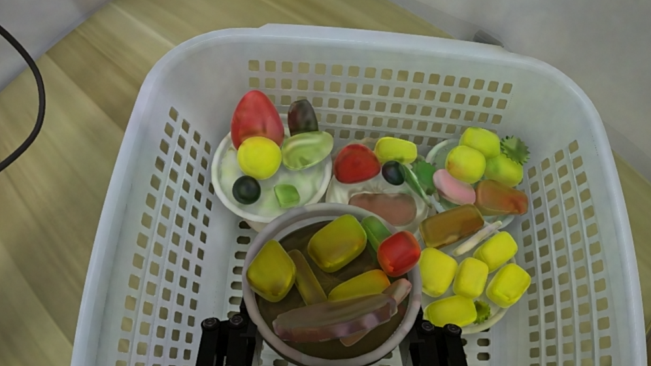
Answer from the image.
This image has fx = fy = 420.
1. to point at the white plastic basket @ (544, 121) how must the gripper move in left right and up down
Move the gripper 0.137m right and 0.059m up.
2. Based on the wrist camera, what up or down move of the end effector aligns it with the cupcake @ (281, 163)?
About 0.035m up.
3. In the approach direction, what's the distance between the fingertips and the cupcake @ (281, 163)?
Around 0.076m to go.
4. How far should the hand move laterally to line up with the cupcake @ (281, 163)?
Just about 0.027m left.
